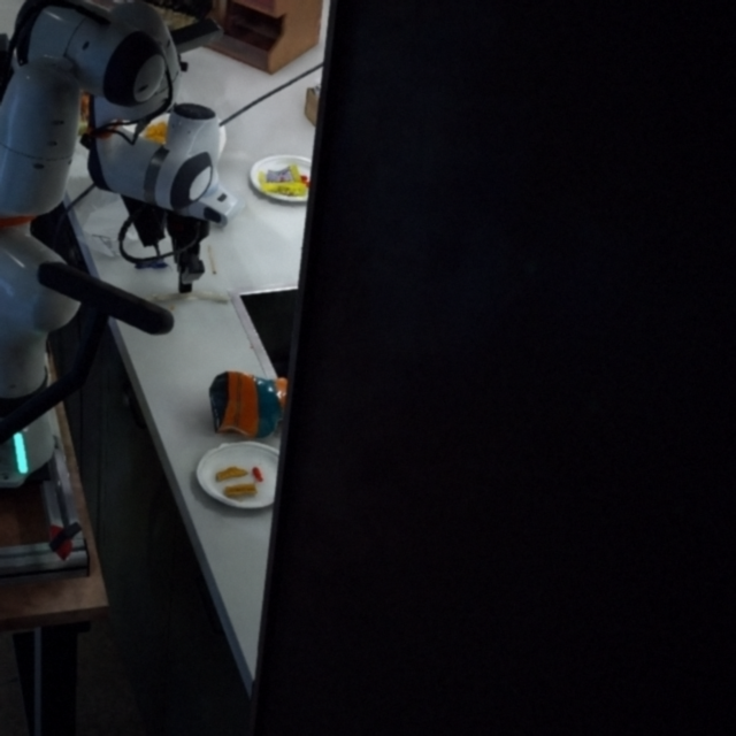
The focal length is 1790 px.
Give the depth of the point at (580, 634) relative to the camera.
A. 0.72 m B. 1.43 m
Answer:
B. 1.43 m
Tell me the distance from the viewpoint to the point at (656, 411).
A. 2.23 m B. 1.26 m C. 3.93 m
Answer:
B. 1.26 m
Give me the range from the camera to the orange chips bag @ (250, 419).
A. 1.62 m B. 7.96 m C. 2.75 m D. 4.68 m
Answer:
C. 2.75 m
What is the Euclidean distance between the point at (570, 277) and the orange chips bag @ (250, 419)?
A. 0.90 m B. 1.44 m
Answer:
B. 1.44 m
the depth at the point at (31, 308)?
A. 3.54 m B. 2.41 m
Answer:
B. 2.41 m
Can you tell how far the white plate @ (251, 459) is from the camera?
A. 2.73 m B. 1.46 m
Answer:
A. 2.73 m
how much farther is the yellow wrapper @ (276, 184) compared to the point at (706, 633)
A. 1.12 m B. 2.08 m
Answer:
B. 2.08 m
